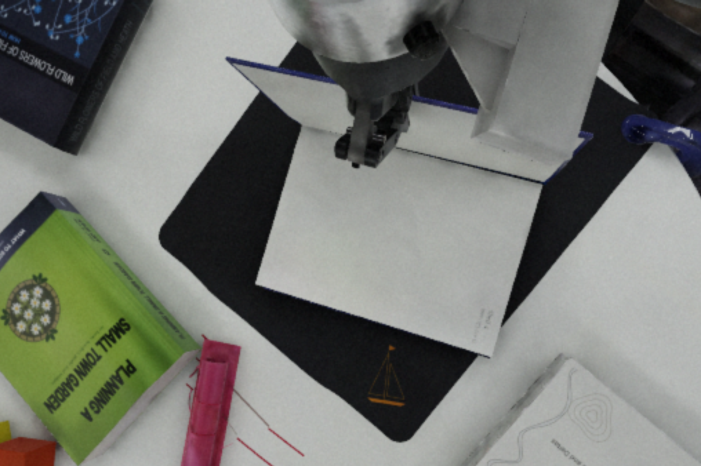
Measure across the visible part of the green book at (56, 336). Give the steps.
True span ≈ 18.4 cm
Edges: (7, 380), (131, 269)
Span in pixels = √((131 - 7)² + (380 - 269)²) = 166 px
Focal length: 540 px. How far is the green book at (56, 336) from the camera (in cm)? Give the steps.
Distance from the camera = focal length × true span / span in pixels = 540 × 18.4 / 166 = 59.9 cm
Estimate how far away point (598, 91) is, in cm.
55.3
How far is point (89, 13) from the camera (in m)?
0.605
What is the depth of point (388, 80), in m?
0.253
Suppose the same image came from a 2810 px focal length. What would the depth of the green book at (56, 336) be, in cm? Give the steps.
Distance from the camera = focal length × true span / span in pixels = 2810 × 18.4 / 166 = 311.5 cm
